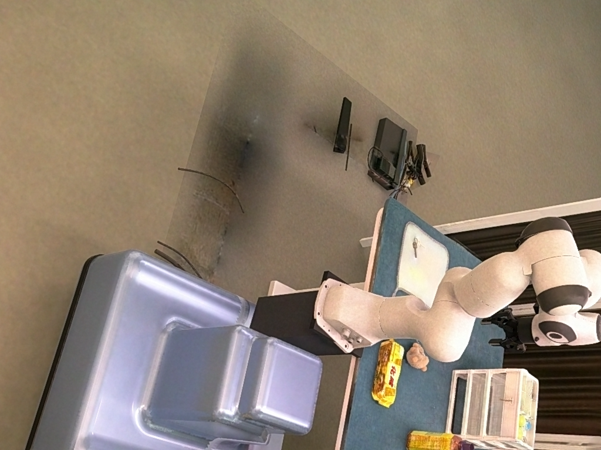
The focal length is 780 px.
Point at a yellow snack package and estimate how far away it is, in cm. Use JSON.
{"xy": [390, 365], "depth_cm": 219.8}
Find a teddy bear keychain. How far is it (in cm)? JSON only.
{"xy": [414, 354], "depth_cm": 229.1}
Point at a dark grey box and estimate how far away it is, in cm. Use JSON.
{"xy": [394, 141], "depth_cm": 356.1}
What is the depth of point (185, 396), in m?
1.978
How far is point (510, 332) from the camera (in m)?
2.200
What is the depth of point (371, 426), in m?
2.167
